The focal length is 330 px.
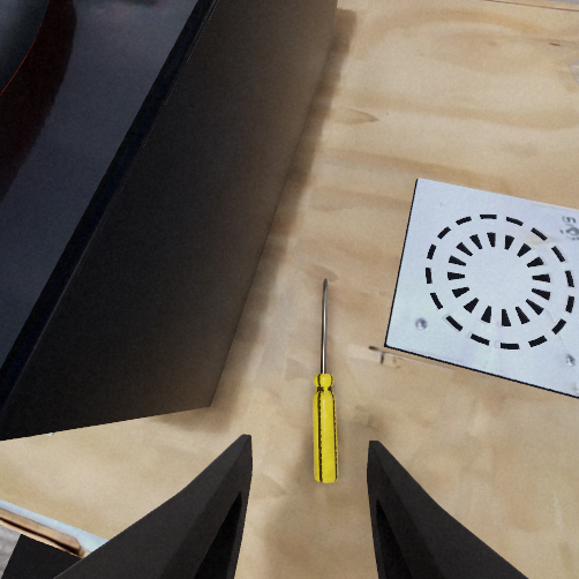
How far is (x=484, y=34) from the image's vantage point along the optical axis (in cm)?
33.7

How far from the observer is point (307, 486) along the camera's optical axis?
0.227m

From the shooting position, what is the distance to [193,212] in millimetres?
144

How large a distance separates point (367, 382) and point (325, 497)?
0.081 metres

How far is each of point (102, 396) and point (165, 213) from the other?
0.068 meters

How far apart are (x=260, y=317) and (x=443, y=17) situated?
38.7cm

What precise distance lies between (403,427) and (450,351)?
0.066 meters

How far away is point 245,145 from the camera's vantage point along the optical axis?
0.595 ft

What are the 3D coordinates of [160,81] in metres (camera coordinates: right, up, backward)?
(-0.043, 0.069, -0.108)

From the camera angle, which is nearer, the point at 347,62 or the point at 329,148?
the point at 329,148

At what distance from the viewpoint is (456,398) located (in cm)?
23.6

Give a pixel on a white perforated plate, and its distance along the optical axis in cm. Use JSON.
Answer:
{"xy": [510, 295], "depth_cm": 25.2}

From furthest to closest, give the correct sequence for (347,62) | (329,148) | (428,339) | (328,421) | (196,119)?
1. (347,62)
2. (329,148)
3. (428,339)
4. (328,421)
5. (196,119)

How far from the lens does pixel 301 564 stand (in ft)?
0.704

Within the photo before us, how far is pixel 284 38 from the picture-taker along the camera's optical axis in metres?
0.198

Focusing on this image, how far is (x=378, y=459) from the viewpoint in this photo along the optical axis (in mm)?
84

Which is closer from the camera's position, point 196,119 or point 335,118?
point 196,119

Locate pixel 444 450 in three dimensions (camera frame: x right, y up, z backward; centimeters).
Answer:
(10.8, -11.1, -22.7)
